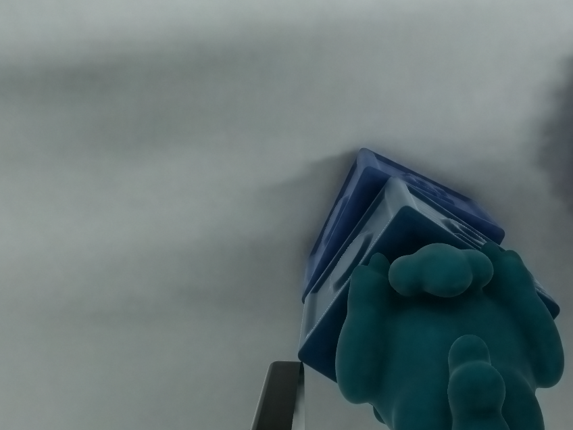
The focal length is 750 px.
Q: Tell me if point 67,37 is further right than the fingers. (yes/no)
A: No.
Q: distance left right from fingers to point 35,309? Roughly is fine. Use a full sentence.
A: Measured left/right from the fingertips, point 35,309 sits 7 in to the left.
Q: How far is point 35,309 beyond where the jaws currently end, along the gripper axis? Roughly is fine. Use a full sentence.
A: The forward distance from the fingertips along the gripper's pointing direction to point 35,309 is 6 in.
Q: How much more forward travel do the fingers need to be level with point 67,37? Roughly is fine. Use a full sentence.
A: To be level with point 67,37, the gripper must still advance 6 in.
